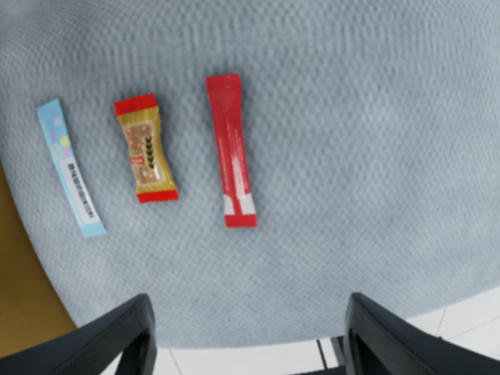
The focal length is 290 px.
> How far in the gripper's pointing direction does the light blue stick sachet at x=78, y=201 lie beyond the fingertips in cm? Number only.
9.8
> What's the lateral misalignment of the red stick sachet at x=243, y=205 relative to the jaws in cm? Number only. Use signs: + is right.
-0.4
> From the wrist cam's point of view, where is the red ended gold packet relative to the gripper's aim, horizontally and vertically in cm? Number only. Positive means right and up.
[-6.3, 4.3]
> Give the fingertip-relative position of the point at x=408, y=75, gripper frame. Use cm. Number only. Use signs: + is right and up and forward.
[10.7, 8.2, 11.2]
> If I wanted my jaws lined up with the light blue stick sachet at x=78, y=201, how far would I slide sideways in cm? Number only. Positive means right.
-12.2
